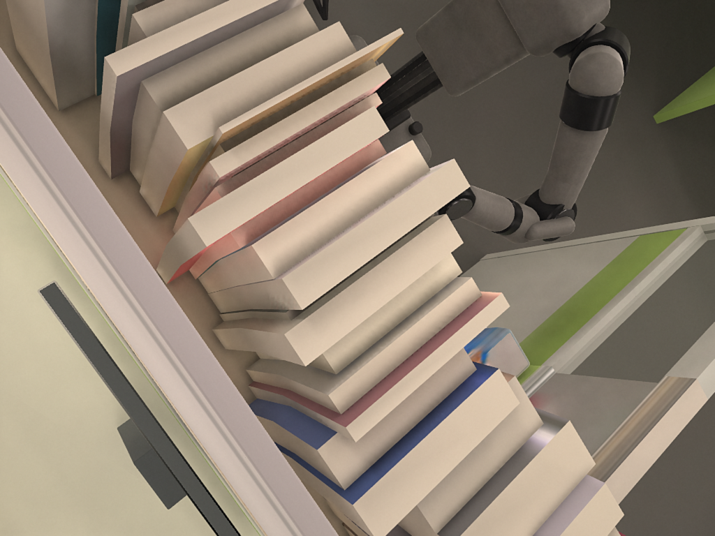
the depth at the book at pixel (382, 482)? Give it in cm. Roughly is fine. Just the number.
48
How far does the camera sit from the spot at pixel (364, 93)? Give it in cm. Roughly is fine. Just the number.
50
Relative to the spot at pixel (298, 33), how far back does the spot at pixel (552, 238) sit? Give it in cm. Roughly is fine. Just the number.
66
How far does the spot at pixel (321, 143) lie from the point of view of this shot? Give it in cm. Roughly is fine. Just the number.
47
